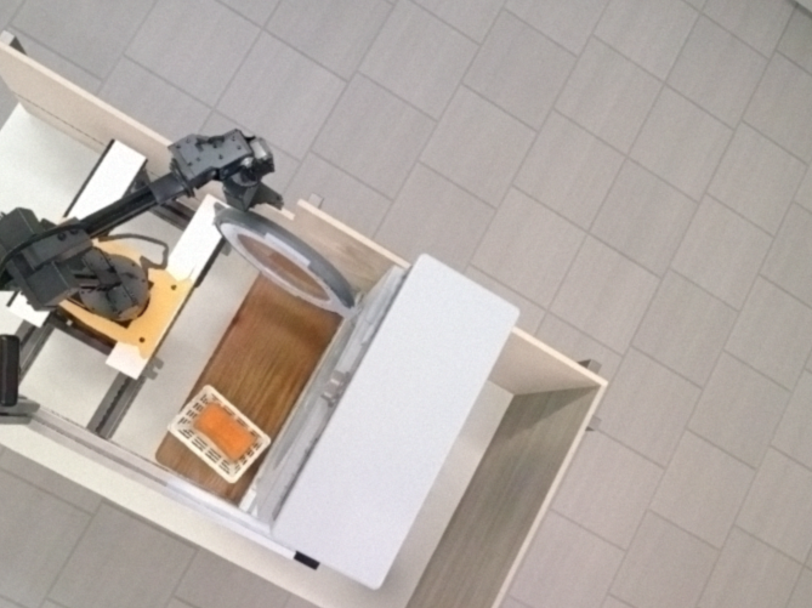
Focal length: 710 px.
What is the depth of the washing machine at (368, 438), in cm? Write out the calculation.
Physical size ≈ 37.6 cm
Edge pixels: (308, 556), (455, 270)
Size in the image = √((455 - 308)² + (556 - 270)²) = 322 px
Distance from the camera = focal length × physical size / size in the image = 710 × 37.6 / 322 = 82.9 cm
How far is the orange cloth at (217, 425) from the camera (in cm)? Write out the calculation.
Physical size ≈ 10.1 cm
Edge pixels: (202, 412), (246, 451)
Size in the image = √((246 - 202)² + (451 - 412)²) = 59 px
Distance from the camera = focal length × physical size / size in the image = 710 × 10.1 / 59 = 121.5 cm
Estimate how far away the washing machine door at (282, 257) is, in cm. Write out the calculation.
Physical size ≈ 26.2 cm
Edge pixels: (213, 208), (358, 311)
Size in the image = √((358 - 213)² + (311 - 208)²) = 178 px
Distance from the camera = focal length × physical size / size in the image = 710 × 26.2 / 178 = 104.5 cm
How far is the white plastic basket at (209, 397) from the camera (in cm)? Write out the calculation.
Physical size ≈ 14.8 cm
Edge pixels: (186, 405), (252, 463)
Size in the image = √((252 - 186)² + (463 - 405)²) = 88 px
Distance from the camera = focal length × physical size / size in the image = 710 × 14.8 / 88 = 119.4 cm
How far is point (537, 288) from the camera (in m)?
2.306
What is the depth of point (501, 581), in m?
1.048
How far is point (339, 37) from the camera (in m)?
2.232
